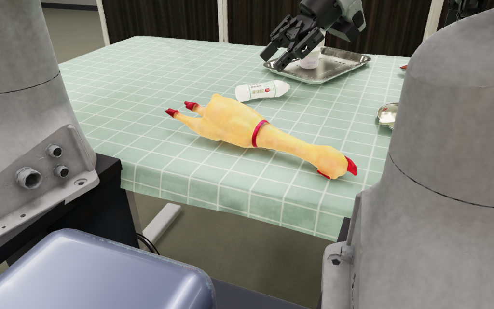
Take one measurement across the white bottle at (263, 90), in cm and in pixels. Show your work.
Actual size ≈ 11.0 cm
Opposite edges: (235, 94), (286, 87)
Size in pixels = sqrt((286 - 235)^2 + (94 - 87)^2) = 51 px
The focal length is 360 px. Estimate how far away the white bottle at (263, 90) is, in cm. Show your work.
Depth = focal length * actual size / size in pixels = 360 * 11.0 / 51 = 77.6 cm
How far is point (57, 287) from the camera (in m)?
0.321
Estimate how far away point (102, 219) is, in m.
0.542
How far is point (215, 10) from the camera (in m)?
1.491
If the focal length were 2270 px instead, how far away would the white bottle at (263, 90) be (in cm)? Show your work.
Depth = focal length * actual size / size in pixels = 2270 * 11.0 / 51 = 489.6 cm
